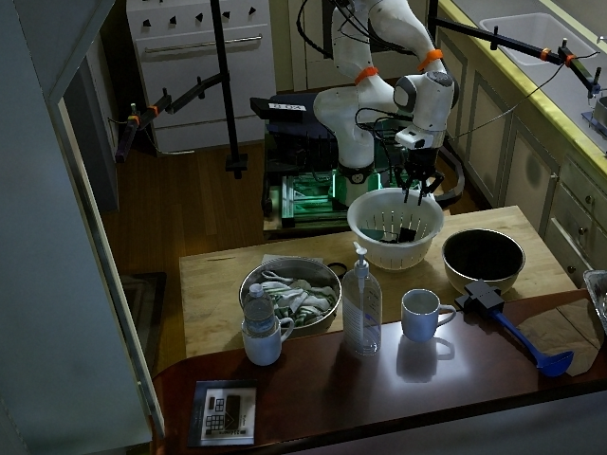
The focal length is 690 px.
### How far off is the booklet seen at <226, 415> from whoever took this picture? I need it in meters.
1.41 meters

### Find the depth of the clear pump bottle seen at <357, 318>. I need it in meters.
1.45 meters

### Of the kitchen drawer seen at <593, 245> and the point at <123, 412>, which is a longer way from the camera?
The kitchen drawer seen at <593, 245>

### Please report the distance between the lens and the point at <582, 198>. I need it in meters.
2.52 meters

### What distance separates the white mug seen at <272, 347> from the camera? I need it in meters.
1.47 meters

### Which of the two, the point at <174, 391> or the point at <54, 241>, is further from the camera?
The point at <174, 391>

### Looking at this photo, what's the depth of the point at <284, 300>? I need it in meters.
1.72 meters

